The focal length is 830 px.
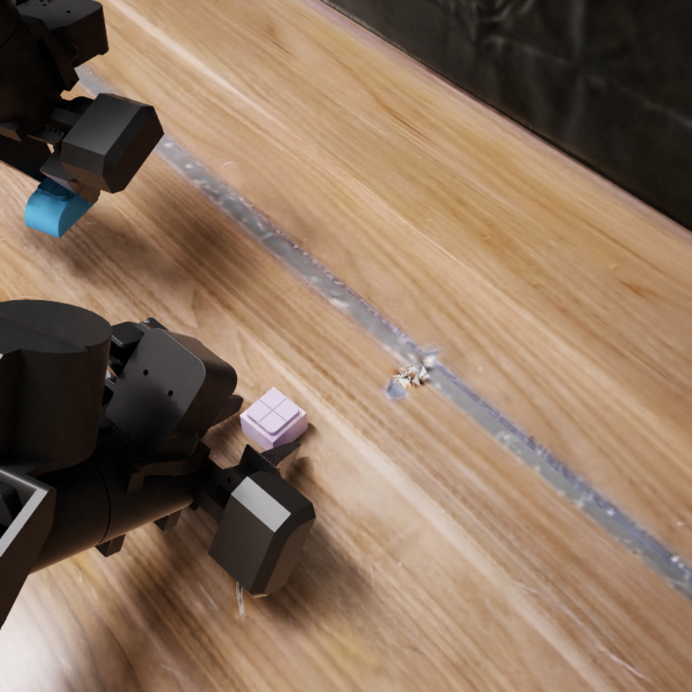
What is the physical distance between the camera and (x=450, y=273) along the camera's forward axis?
656 mm

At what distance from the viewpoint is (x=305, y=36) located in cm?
86.9

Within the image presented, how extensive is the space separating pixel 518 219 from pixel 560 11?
171mm

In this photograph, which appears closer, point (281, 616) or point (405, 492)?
point (281, 616)

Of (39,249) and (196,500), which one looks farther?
(39,249)

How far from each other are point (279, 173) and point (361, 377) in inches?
9.23

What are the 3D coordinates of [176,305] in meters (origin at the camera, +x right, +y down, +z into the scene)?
(-0.131, -0.032, 0.636)

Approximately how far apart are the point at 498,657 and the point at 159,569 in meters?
0.206

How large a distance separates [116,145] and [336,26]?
1.451ft

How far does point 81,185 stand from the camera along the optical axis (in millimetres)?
590

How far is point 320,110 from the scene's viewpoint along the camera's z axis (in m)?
0.789

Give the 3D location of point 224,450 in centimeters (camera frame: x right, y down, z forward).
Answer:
(-8.1, 7.0, 55.5)

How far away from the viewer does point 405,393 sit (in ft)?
1.915

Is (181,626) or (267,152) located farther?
(267,152)

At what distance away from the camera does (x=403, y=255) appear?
669 millimetres

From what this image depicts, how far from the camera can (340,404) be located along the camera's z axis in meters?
0.578

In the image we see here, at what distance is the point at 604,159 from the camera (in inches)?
28.58
